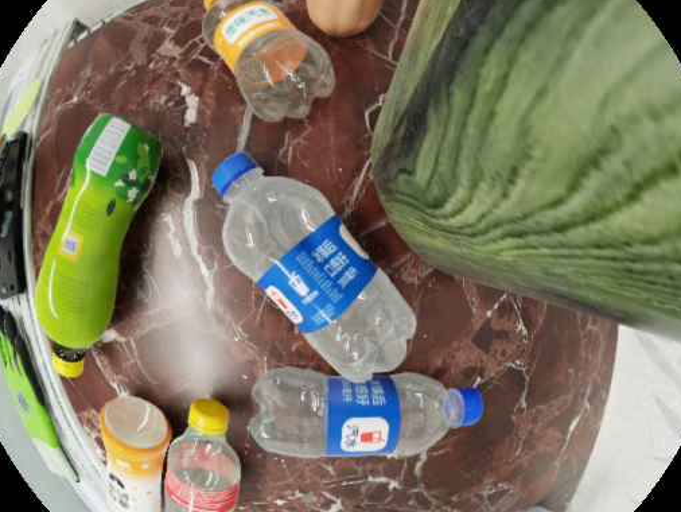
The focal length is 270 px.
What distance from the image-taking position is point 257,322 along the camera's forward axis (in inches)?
7.07

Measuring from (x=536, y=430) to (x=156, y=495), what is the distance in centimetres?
40.9

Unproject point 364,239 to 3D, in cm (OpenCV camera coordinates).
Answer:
(1.7, -1.2, 18.8)

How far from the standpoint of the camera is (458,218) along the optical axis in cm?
9.6

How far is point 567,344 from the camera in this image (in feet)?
0.697

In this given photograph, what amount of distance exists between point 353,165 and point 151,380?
0.240 meters

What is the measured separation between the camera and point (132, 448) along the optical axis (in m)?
0.112

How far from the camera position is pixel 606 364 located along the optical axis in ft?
0.739

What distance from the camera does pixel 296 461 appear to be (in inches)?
7.16

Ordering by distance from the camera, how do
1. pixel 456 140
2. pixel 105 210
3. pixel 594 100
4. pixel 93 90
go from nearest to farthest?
pixel 594 100, pixel 456 140, pixel 105 210, pixel 93 90

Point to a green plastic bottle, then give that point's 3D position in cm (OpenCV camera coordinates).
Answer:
[81,303], at (-16.9, 3.1, 11.5)

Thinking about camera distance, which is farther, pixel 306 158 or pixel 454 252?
pixel 306 158

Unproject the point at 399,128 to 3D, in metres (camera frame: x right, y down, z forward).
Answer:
(0.026, -0.057, 0.110)

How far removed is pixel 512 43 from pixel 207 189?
0.635 feet

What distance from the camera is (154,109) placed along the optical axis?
16.9cm

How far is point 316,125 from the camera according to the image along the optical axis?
7.24 inches

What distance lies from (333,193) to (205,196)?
9.4 centimetres

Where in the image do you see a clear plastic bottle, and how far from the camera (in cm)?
(302, 275), 12.6 cm

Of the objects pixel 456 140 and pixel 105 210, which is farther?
pixel 105 210
